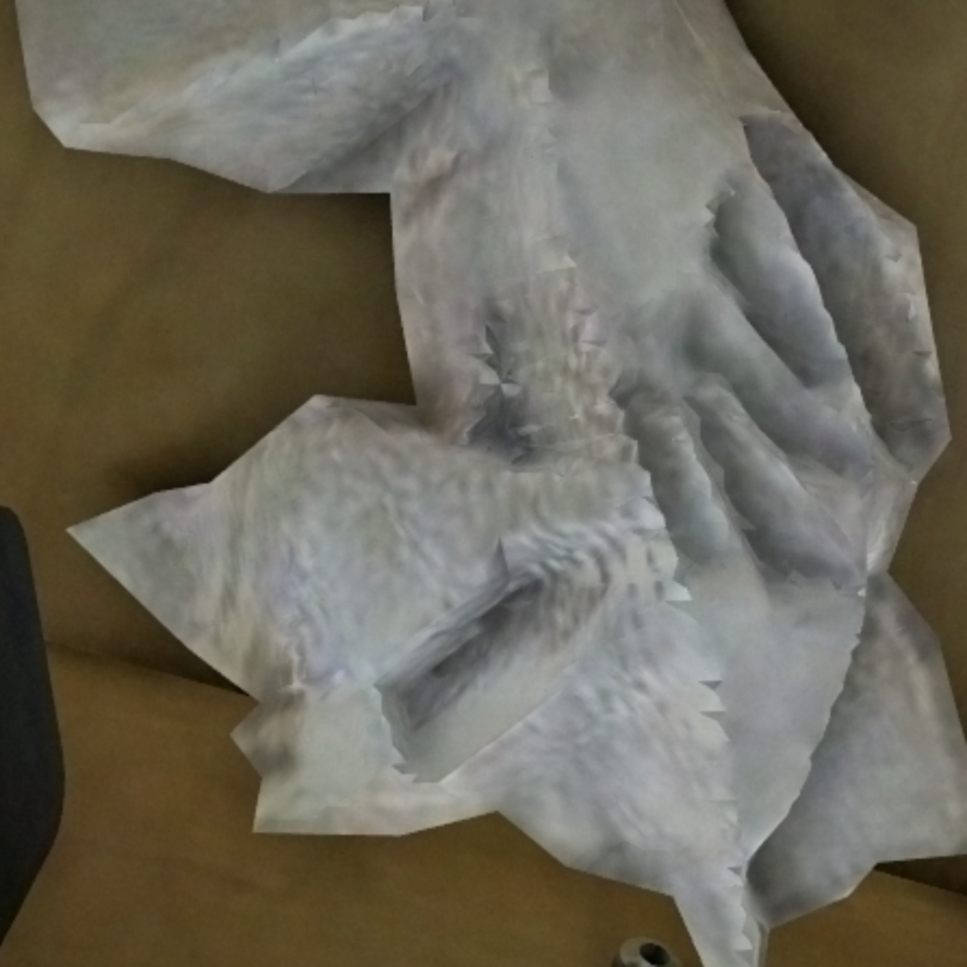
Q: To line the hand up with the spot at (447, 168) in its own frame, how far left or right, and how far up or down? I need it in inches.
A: You'd move 0.9 in left and 0.8 in up.
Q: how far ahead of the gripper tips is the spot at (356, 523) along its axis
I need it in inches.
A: Around 0.8 in to go.
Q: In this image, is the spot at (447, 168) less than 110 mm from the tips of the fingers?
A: yep
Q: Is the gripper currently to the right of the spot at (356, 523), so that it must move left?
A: yep
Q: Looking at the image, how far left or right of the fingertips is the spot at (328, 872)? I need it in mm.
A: Should be 37 mm left.
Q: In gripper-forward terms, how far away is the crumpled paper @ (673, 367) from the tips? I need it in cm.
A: About 1.6 cm, forward only.
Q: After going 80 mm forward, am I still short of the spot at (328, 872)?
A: nope
